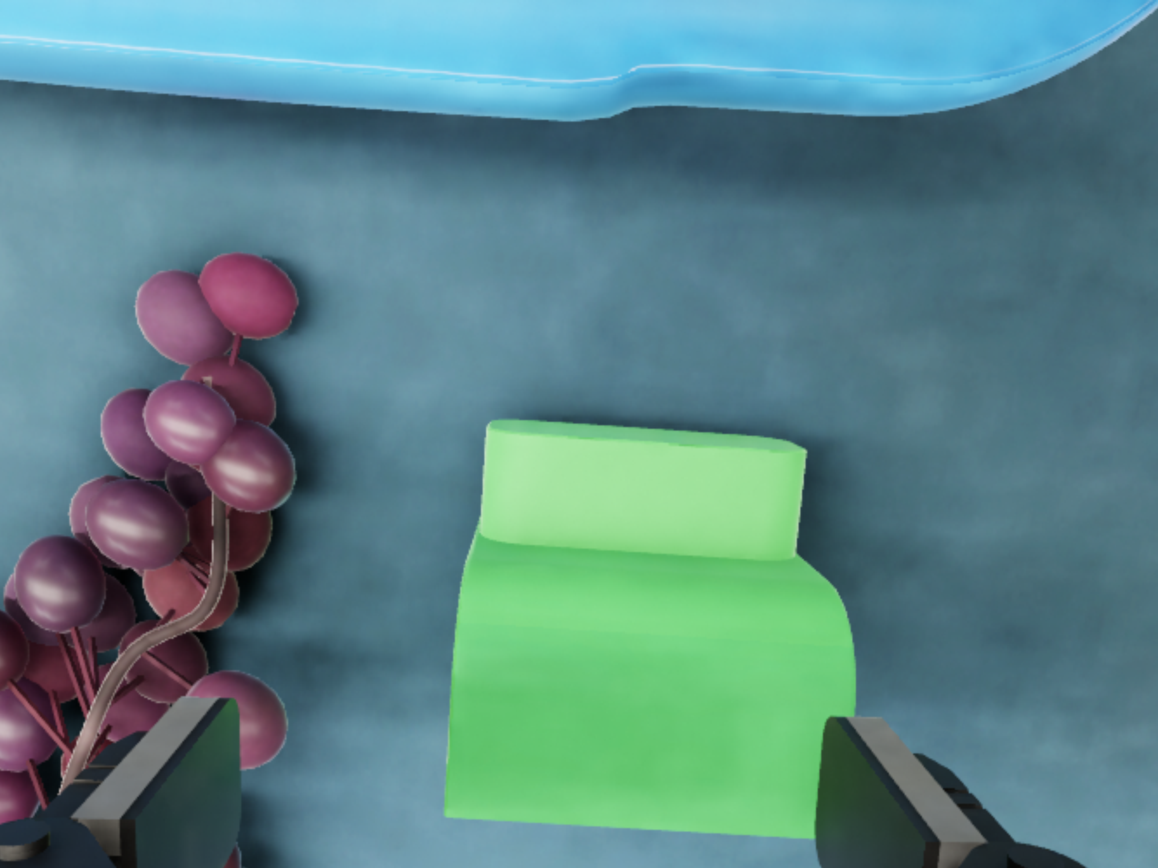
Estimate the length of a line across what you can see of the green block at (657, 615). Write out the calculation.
Physical size ≈ 6.9 cm
Edges: (645, 829), (668, 430)
Size in the image = √((668 - 645)² + (829 - 430)²) = 400 px
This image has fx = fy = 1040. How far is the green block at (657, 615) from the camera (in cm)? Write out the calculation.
Depth = focal length × physical size / size in the image = 1040 × 6.9 / 400 = 17.9 cm
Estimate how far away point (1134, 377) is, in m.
0.217
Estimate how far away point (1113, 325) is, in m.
0.215
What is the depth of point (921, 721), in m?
0.228
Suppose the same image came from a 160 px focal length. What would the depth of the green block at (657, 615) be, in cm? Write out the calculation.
Depth = focal length × physical size / size in the image = 160 × 6.9 / 400 = 2.8 cm
